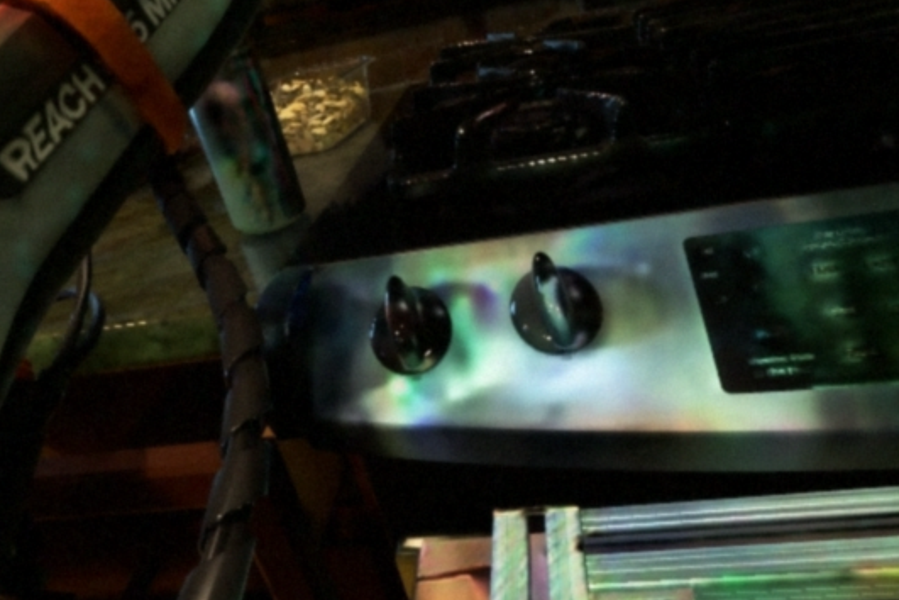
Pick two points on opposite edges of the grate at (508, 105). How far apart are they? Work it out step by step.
True size ≈ 21.8 cm
Endpoints: (391, 124), (695, 75)
Apparent size = sqrt((695 - 391)^2 + (124 - 75)^2) = 308 px
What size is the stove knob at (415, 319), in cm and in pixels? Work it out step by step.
True size ≈ 5.0 cm
Endpoints: (394, 374), (428, 289)
Apparent size = sqrt((428 - 394)^2 + (374 - 289)^2) = 92 px
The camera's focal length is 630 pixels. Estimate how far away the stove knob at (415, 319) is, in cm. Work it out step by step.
Depth = focal length * true size / apparent size = 630 * 5.0 / 92 = 34.2 cm
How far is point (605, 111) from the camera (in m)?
0.41
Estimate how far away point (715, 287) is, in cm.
32.2
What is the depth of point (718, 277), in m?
0.33
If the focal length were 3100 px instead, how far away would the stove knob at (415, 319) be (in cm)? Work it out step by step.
Depth = focal length * true size / apparent size = 3100 * 5.0 / 92 = 168.5 cm
